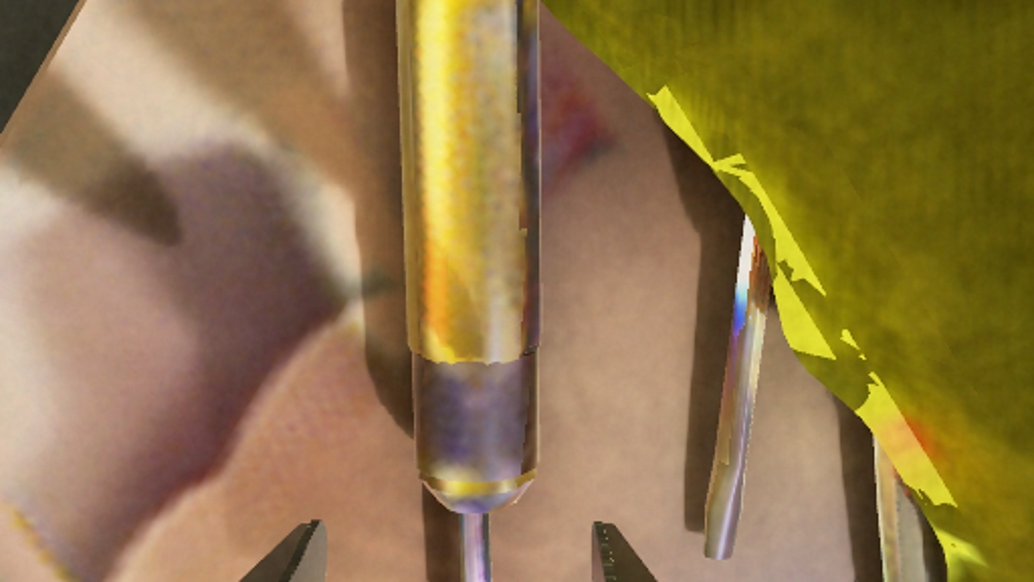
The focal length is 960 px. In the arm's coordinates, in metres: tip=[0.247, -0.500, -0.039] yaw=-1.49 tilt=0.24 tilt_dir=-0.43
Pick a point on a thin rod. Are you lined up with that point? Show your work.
Thin rod: at (752, 328)
Going straight down, the gripper lands at: (450, 477)
Error right in the image ≈ 0.045 m
Error up in the image ≈ 0.017 m
Image right, in the arm's axes = (cos(yaw), sin(yaw)) = (cos(-1.49), sin(-1.49)) = (0.081, -0.997)
Image up, in the arm's axes = (-sin(yaw), cos(yaw)) = (0.997, 0.081)
Move = error right × image right + error up × image up = 0.045 × (0.081, -0.997) + 0.017 × (0.997, 0.081) = (0.021, -0.043) m
New position = tip + move = (0.247, -0.500) + (0.021, -0.043) = (0.268, -0.543) m
Distance to move = √(0.021² + (-0.043)²) = 0.048 m
Lined up (within 0.02 m)? 0.048 ≥ 0.02, so no
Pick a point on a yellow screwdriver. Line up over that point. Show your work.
Yellow screwdriver: at (479, 108)
Going straight down, the gripper lands at: (450, 477)
Error right in the image ≈ 0.004 m
Error up in the image ≈ 0.049 m
Image right, in the arm's axes = (cos(yaw), sin(yaw)) = (cos(-1.49), sin(-1.49)) = (0.081, -0.997)
Image up, in the arm's axes = (-sin(yaw), cos(yaw)) = (0.997, 0.081)
Move = error right × image right + error up × image up = 0.004 × (0.081, -0.997) + 0.049 × (0.997, 0.081) = (0.049, 0.000) m
New position = tip + move = (0.247, -0.500) + (0.049, 0.000) = (0.296, -0.500) m
Distance to move = √(0.049² + 0.000²) = 0.049 m
Lined up before the move (within 0.02 m)? 0.049 ≥ 0.02, so no
